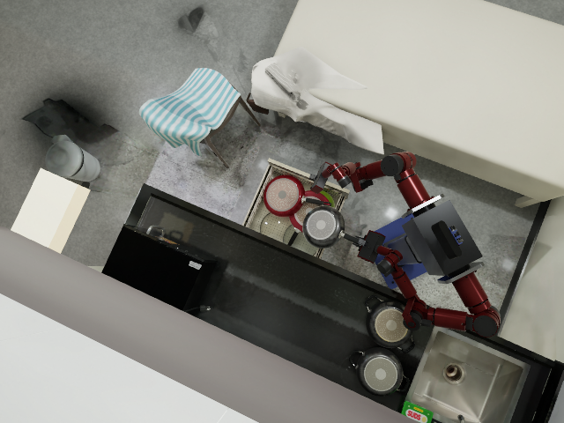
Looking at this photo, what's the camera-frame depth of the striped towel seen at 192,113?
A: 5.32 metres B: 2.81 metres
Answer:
B: 2.81 metres
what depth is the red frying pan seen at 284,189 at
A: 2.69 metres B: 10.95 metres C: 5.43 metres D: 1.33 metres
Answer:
A: 2.69 metres
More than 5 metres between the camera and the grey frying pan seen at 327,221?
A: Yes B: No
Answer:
B: No
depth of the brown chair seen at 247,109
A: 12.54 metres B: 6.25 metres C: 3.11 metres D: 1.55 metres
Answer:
C: 3.11 metres
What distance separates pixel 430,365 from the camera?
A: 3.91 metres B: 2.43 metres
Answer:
B: 2.43 metres
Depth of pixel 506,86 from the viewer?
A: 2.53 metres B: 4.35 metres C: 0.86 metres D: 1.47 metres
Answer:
A: 2.53 metres
